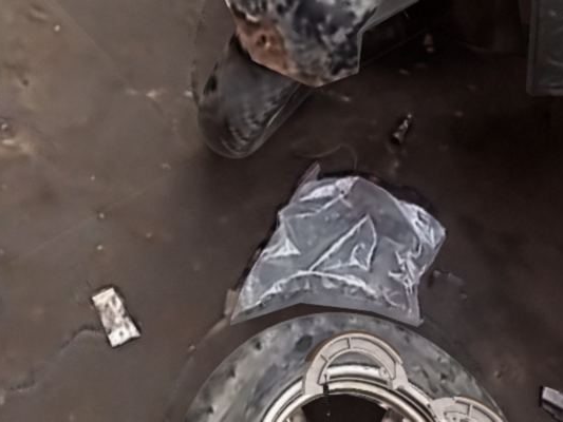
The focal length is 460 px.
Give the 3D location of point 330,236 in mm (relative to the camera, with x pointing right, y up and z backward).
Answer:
(73, -39, -695)

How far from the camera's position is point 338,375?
54.0cm

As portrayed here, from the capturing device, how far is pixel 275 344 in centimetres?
51.5

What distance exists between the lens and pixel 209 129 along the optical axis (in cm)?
57.4

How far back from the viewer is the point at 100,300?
61.7 centimetres

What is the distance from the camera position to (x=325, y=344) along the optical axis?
50.7cm

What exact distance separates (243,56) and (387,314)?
0.408 metres

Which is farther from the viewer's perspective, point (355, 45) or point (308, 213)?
point (308, 213)

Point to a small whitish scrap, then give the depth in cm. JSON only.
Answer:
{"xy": [125, 328], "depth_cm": 60.2}

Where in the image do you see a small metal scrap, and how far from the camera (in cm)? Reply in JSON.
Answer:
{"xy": [560, 413], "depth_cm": 62.4}

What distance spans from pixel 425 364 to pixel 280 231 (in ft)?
0.897

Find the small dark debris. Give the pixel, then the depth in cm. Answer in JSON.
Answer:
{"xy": [398, 135], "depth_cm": 84.8}

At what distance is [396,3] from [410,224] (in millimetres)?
348

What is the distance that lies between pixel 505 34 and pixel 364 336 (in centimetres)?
57.7

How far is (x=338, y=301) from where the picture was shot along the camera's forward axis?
64.8cm

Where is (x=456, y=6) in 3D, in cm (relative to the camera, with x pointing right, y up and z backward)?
(28.9, 33.7, -76.6)

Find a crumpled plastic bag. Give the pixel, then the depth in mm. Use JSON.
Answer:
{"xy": [359, 230], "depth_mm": 702}

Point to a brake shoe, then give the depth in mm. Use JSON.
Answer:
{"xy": [321, 356], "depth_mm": 509}

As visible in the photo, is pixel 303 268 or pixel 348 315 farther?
pixel 303 268

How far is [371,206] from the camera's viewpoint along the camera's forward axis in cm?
72.9

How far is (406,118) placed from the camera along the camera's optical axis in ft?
2.885

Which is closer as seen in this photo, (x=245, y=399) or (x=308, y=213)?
(x=245, y=399)
